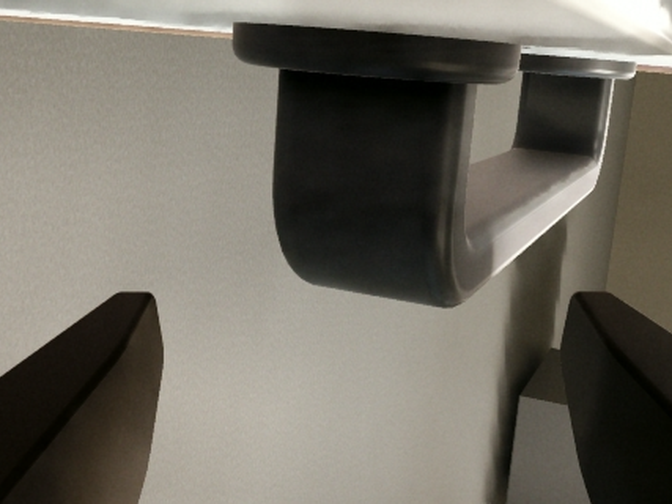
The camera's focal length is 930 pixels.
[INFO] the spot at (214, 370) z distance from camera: 109 centimeters
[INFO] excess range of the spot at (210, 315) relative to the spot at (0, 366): 31 centimeters
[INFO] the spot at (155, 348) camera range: 10 centimeters
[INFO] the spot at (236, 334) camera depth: 113 centimeters
